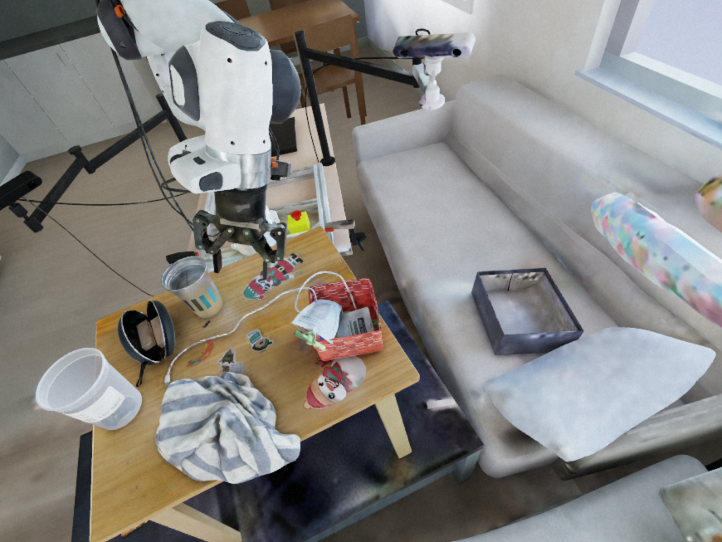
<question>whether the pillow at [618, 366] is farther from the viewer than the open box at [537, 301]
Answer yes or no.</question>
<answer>No</answer>
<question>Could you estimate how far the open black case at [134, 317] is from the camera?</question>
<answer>0.829 meters</answer>
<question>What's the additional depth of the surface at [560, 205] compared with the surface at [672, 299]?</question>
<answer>0.381 meters</answer>
